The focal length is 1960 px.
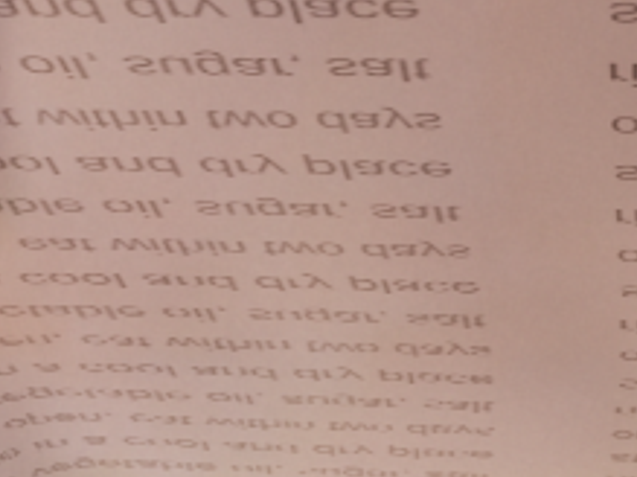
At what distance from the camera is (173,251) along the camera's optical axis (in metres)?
0.096

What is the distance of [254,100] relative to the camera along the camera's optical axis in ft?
0.265

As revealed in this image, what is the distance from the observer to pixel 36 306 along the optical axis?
4.10 inches

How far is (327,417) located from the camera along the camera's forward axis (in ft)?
0.391

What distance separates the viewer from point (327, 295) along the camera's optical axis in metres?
0.101

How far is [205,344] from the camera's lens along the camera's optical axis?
108 mm

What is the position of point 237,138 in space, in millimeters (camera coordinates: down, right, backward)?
(-4, -3, -84)

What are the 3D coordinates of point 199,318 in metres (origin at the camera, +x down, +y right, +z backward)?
(0.004, -0.006, -0.105)

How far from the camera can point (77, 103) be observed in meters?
0.082

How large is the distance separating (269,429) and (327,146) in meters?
0.041

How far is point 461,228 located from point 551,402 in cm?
2.6

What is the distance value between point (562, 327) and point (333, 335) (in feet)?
0.041

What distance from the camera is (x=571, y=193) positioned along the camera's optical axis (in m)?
0.087

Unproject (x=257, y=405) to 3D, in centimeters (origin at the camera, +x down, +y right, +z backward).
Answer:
(1.0, -0.4, -11.8)

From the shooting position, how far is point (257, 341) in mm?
107
